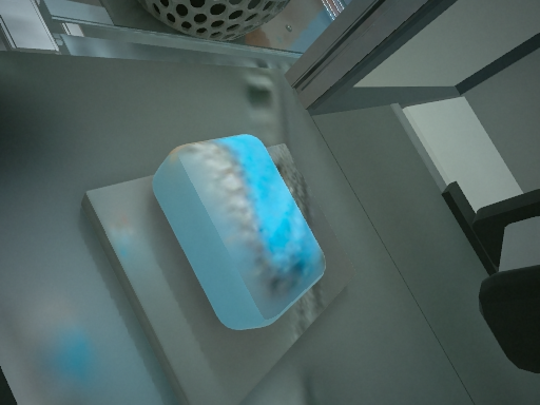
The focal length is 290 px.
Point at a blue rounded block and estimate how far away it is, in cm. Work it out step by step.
Position in the image: (237, 198)
Edges: (194, 142), (284, 311)
Size in the image = √((284 − 194)² + (311 − 142)²) = 191 px
Physical size ≈ 8.3 cm
Distance from the camera = focal length × physical size / size in the image = 290 × 8.3 / 191 = 12.6 cm
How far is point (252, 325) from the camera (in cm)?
12.0
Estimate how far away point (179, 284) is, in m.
0.137
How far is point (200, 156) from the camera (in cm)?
12.4
